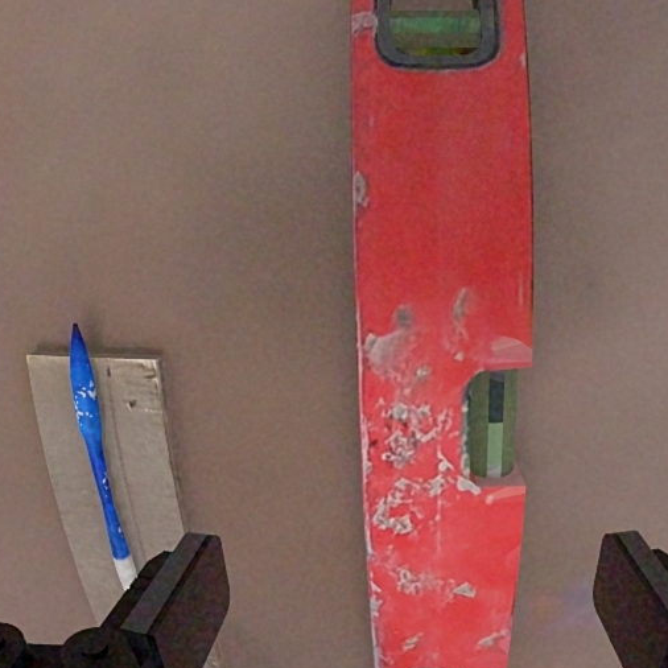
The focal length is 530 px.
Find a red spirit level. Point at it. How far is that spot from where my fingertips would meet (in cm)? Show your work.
Where the fingertips would meet: pixel (412, 562), depth ≈ 11.2 cm
Red spirit level: pixel (446, 606), depth ≈ 19.0 cm
Forward = object depth − fingertip depth = 19.0 − 11.2 = 7.8 cm
Right of the fingertips ≈ 1.5 cm
Down from the fingertips ≈ 6.7 cm
Total distance = √(forward² + right² + down²) = √(7.8² + 1.5² + 6.7²) = 10.4 cm
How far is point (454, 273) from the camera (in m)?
0.174
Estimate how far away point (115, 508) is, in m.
0.206
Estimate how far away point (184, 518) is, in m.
0.209
